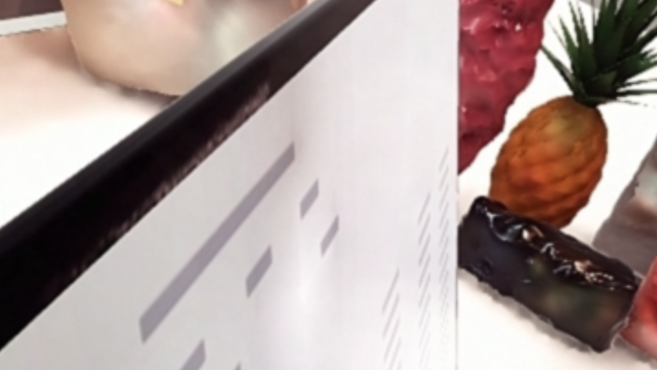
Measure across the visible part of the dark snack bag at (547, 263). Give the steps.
Real size ~ 5.7 cm
Opposite edges: (523, 306), (565, 233)
Size in the image = sqrt((565 - 523)**2 + (306 - 233)**2) = 84 px
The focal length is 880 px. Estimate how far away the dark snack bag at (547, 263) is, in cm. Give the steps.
Depth = focal length * real size / size in the image = 880 * 5.7 / 84 = 59.7 cm
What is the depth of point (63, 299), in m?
0.089
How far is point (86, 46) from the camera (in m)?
0.674
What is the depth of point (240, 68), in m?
0.137
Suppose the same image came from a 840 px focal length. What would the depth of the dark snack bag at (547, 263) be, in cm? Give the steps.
Depth = focal length * real size / size in the image = 840 * 5.7 / 84 = 57.0 cm
